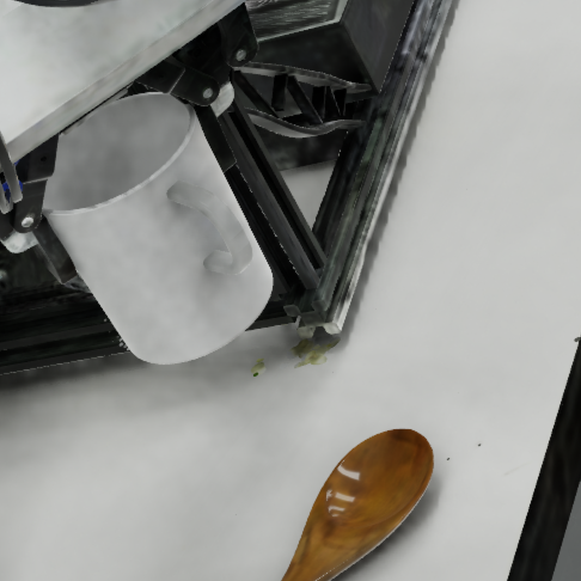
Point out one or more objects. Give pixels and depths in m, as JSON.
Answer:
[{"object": "wooden spoon", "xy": [385, 459], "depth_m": 1.077}, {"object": "white mug", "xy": [145, 216], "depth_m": 0.983}]

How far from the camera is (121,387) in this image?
48.04 inches

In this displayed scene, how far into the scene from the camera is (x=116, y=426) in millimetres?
1198

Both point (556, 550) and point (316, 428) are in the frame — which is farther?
point (316, 428)

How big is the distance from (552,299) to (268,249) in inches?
4.92

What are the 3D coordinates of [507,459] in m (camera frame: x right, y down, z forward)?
(0.087, 0.068, 1.062)

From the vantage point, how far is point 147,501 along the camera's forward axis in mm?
1144

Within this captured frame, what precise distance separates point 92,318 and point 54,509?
0.306ft

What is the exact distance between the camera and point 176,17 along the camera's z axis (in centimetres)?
84.5

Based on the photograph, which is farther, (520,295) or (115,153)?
(520,295)

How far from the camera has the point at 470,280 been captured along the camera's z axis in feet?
3.83

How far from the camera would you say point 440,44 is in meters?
1.33

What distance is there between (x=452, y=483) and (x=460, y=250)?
0.16m

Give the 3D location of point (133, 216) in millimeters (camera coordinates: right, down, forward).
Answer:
(-59, -27, 981)

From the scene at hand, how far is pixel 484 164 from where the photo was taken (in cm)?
123.2

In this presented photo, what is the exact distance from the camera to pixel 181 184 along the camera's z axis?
3.219 ft

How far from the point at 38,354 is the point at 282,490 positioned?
0.567 ft

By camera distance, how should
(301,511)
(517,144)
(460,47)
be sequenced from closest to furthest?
(301,511)
(517,144)
(460,47)
